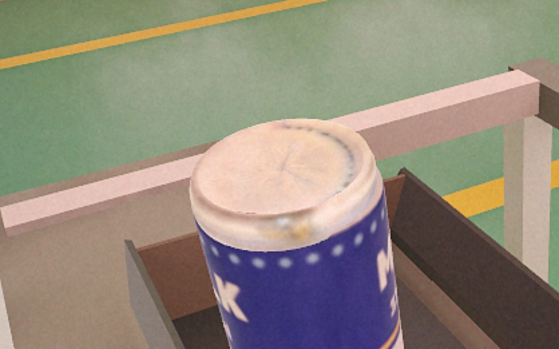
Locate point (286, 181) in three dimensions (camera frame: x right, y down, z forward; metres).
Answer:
(0.002, 0.002, 0.269)

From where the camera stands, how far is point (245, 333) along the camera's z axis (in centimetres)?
28.1

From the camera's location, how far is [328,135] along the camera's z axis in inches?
11.52

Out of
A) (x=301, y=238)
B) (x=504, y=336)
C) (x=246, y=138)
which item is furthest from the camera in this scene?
(x=504, y=336)

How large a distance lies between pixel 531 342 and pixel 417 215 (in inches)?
3.99

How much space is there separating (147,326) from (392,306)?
0.139 metres

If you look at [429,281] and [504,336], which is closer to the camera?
[504,336]

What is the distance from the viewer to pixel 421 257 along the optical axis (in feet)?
1.357

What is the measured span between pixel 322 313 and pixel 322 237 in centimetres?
3.0

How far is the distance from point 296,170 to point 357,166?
0.021 metres

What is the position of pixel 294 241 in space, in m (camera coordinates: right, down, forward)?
(0.005, 0.021, 0.251)

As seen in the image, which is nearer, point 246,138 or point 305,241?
point 305,241

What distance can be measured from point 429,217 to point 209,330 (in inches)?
4.92

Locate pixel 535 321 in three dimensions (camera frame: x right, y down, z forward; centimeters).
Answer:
(10.8, 6.2, 33.5)

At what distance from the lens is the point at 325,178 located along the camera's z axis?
0.267 meters

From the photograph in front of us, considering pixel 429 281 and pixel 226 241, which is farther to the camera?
pixel 429 281

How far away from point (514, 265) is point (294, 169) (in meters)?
0.128

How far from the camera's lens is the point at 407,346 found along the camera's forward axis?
37.7 centimetres

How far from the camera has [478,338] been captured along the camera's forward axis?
367mm

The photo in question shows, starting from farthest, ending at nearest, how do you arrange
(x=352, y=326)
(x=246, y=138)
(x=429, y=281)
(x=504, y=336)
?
1. (x=429, y=281)
2. (x=504, y=336)
3. (x=246, y=138)
4. (x=352, y=326)

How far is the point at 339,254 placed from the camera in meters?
0.259

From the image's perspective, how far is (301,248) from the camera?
0.254 m

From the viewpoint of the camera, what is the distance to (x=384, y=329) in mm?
286
